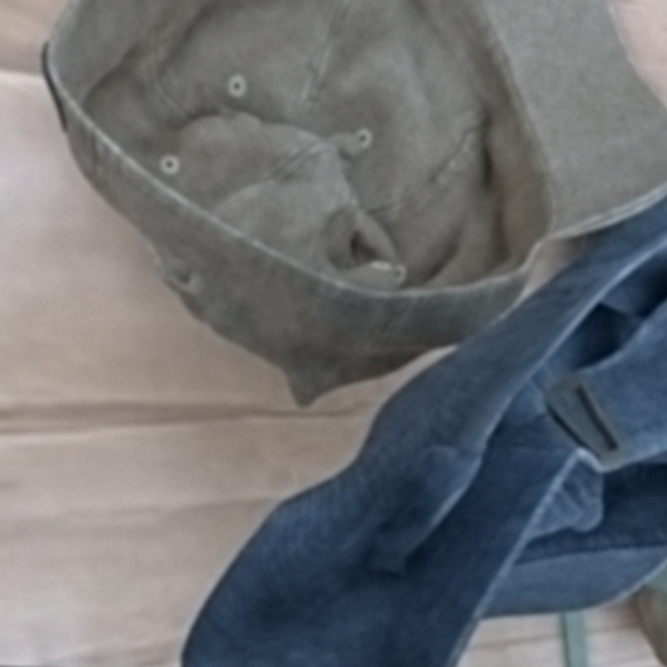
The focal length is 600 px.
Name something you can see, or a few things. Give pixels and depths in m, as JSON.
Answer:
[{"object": "tan cap", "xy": [353, 215], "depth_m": 0.241}, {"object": "blue cap", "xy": [322, 599], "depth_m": 0.091}]

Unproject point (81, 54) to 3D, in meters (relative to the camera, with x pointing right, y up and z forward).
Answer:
(-0.074, 0.080, 0.180)

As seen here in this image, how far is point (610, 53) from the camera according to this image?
32.0 centimetres

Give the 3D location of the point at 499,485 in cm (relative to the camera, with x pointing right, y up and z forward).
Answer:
(2.8, -2.7, 10.3)

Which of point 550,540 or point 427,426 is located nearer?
point 427,426

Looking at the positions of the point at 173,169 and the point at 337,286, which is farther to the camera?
the point at 173,169

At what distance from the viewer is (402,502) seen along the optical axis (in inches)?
3.25

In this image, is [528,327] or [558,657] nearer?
[528,327]

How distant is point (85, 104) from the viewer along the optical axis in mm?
211

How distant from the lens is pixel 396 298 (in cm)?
18.0

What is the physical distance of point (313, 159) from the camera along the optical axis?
0.775 ft

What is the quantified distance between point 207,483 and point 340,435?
7.4 cm

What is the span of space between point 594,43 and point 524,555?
24.3 centimetres

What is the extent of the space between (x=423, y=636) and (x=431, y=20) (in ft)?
0.913

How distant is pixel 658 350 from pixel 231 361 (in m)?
0.190

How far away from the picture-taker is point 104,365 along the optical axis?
0.261m

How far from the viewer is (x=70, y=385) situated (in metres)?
0.256

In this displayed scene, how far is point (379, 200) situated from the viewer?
29.6 centimetres
